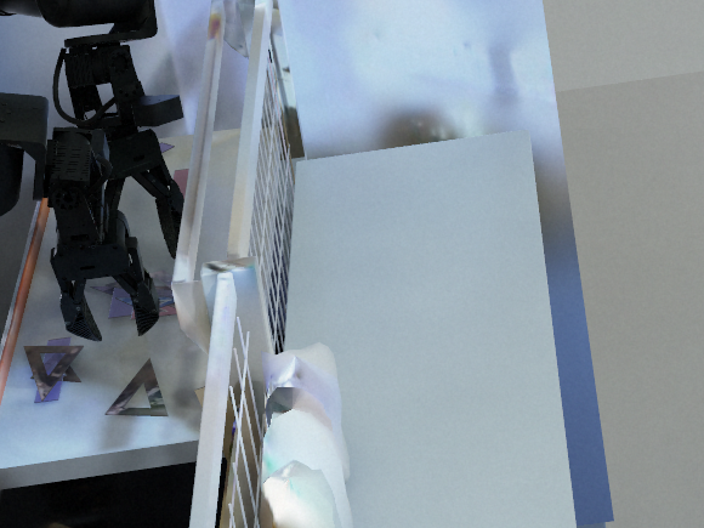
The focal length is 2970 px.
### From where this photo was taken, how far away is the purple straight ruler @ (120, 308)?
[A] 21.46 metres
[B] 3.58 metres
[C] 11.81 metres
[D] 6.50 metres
B

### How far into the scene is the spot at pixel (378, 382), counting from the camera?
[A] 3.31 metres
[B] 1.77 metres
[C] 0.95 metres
A

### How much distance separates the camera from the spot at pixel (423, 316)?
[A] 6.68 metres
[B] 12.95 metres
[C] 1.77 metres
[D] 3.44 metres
D

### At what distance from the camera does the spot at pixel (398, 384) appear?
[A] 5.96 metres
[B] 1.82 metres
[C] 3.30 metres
C

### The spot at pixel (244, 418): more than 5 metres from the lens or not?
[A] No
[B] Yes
A

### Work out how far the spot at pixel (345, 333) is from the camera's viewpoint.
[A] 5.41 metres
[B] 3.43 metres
B

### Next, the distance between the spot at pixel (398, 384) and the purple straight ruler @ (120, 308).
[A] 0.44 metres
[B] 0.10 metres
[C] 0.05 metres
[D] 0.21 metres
A

